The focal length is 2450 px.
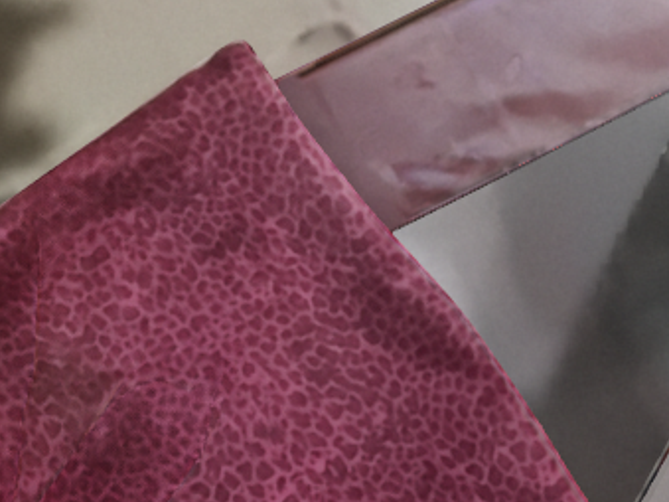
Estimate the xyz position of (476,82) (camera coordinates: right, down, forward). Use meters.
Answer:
(0.075, -0.089, 1.289)

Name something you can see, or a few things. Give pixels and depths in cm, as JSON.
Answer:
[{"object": "pink patterned cloth", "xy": [105, 372], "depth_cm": 124.1}]

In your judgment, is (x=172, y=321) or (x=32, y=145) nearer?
(x=172, y=321)

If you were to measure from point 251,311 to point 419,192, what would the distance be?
4.29 inches

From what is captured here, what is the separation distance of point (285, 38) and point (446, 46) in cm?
81.6

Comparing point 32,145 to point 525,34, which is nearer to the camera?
point 525,34

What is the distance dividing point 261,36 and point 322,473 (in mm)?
904

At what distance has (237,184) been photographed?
4.091 feet

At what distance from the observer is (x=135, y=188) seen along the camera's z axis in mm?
1250

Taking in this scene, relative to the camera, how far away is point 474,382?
123.8 centimetres

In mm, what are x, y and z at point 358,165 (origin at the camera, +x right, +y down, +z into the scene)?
(12, -45, 1280)

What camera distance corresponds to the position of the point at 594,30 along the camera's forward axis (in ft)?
4.249

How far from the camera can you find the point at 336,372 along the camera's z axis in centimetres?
125.3

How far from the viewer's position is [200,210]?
4.096 ft

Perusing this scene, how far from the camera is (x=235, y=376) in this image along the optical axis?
4.098 ft

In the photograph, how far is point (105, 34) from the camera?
82.37 inches

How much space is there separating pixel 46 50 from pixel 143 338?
0.880m
